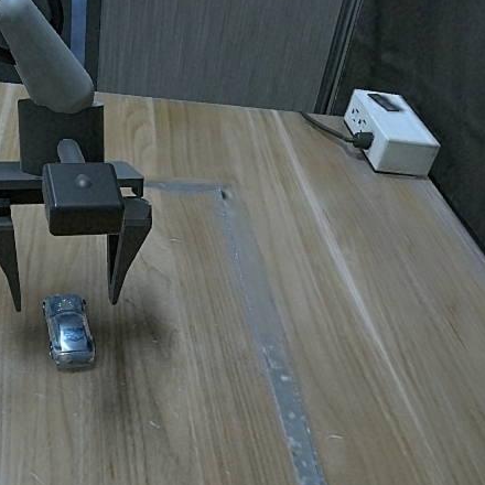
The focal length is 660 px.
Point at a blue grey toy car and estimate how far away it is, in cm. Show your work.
Location: (72, 309)
Edges: (49, 333), (87, 327)
Span in the image = sqrt((87 - 49)^2 + (333 - 327)^2) = 38 px
Real span: about 2.9 cm
Depth = focal length * real span / span in the image = 660 * 2.9 / 38 = 50.4 cm
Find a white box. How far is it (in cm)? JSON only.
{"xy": [368, 117], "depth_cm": 83.0}
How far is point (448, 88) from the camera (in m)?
0.840
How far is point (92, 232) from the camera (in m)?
0.377
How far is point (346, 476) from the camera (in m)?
0.460
